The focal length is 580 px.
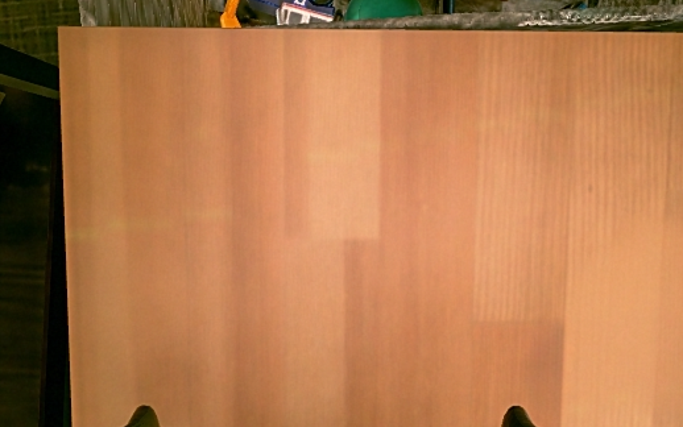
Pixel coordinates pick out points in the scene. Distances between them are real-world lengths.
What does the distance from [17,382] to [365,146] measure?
0.526m

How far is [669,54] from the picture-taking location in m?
0.272

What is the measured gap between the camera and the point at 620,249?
279 mm

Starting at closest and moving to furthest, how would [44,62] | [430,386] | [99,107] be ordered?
[99,107]
[430,386]
[44,62]

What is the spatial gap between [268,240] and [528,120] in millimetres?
131

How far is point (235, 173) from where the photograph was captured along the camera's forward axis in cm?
26.5

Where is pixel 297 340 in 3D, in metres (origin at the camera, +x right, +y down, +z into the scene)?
(-0.021, 0.060, 0.273)

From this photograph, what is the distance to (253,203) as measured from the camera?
0.266 m

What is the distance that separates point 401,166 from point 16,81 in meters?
0.328

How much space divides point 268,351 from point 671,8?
330 mm

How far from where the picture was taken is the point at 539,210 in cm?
27.5

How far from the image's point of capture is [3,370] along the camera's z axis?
23.46 inches

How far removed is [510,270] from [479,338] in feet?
0.115

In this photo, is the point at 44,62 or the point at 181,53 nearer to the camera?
the point at 181,53

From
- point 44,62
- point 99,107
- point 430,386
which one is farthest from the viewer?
point 44,62

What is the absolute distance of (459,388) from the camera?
0.280m

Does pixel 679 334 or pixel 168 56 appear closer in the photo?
pixel 168 56

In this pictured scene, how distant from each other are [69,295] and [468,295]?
18.6 cm

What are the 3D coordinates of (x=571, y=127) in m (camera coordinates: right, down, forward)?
(0.105, -0.040, 0.272)

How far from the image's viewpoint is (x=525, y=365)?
0.281 m

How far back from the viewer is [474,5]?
2.384 ft

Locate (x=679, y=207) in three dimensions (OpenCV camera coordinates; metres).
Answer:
(0.157, -0.003, 0.279)
